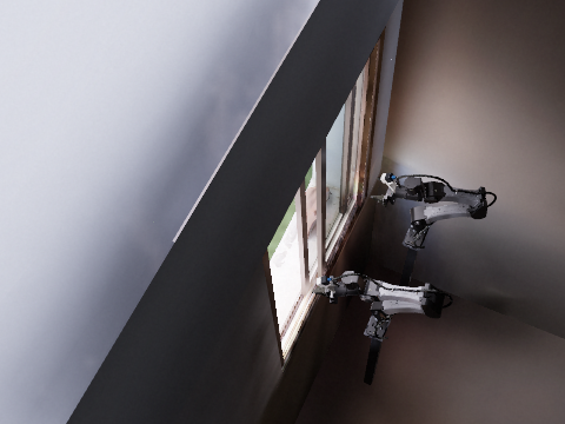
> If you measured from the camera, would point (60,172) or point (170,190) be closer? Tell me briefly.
Point (60,172) is in front.
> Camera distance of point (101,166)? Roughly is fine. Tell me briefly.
Looks like 1.5 m.
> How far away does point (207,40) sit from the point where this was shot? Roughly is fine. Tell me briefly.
Its depth is about 1.7 m.
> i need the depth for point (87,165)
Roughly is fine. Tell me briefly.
1.4 m.
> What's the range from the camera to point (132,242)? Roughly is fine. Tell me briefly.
1.7 m.
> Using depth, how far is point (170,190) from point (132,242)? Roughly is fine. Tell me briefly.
I'd say 0.2 m.
